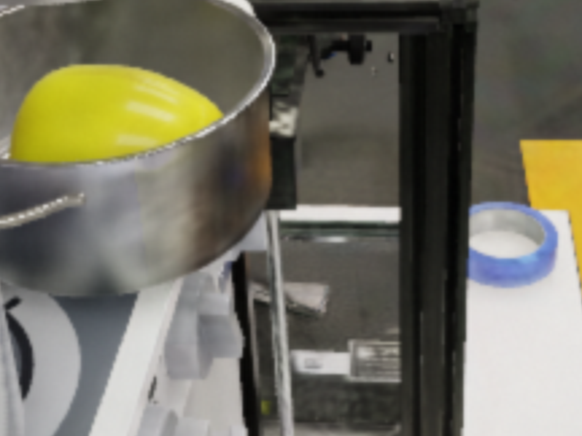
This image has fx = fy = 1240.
Query: How much more remote from the camera is the spot at (x=569, y=421) than the spot at (x=189, y=12)? Report lengths in m. Digits only.
Result: 0.623
Query: What depth does the camera see the blue tape roll seen at (x=478, y=216) at? Report lengths in m. Digits only.
Result: 1.264
Query: Tell me the distance from the viewpoint to the spot at (x=87, y=170). Report lengths in m. Digits only.
Result: 0.355
Query: Where along the depth axis is the spot at (x=214, y=90), counting from the camera? Report lengths in m. Digits only.
Result: 0.455
Query: camera to the spot at (x=410, y=98) distance pls
Report lengths in m. Digits only.
Result: 0.679
Query: distance camera the spot at (x=424, y=146)
Report lengths in m. Digits only.
Result: 0.696
